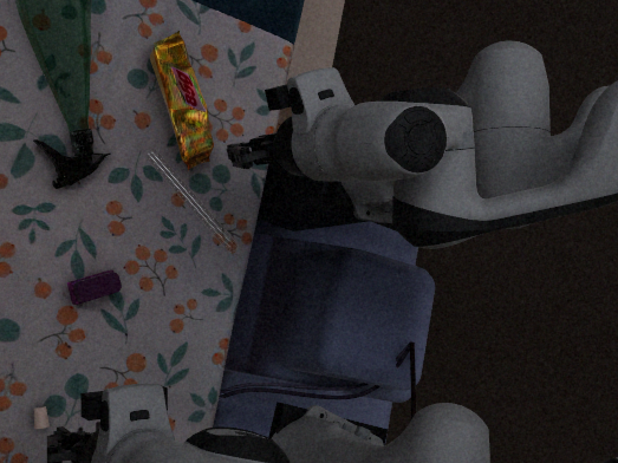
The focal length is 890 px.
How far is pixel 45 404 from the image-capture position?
1.22 meters

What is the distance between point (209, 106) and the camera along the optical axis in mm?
1371

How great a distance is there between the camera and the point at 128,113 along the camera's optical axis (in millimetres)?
1305

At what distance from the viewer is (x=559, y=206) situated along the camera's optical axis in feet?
3.21

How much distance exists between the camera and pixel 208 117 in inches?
51.84

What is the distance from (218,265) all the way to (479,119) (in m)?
0.45

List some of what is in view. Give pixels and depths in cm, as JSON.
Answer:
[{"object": "purple block", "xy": [89, 293], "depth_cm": 121.6}, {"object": "clear tube", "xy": [179, 182], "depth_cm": 131.6}, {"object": "yellow snack package", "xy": [184, 123], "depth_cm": 130.1}]

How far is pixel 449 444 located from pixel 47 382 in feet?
1.80

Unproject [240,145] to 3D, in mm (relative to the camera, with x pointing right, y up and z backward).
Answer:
(-88, 110, -1141)

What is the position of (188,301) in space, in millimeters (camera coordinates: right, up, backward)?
(-180, -105, -1334)

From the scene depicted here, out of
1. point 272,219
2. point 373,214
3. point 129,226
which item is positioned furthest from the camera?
point 272,219

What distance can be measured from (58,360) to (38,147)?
29.7cm

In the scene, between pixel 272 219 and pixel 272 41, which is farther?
pixel 272 219

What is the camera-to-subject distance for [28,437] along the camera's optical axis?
120.4 cm

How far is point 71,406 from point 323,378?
463 mm

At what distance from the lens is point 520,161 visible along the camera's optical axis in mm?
1151

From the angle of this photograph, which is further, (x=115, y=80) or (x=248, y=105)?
(x=248, y=105)

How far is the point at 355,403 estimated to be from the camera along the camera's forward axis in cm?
189.3
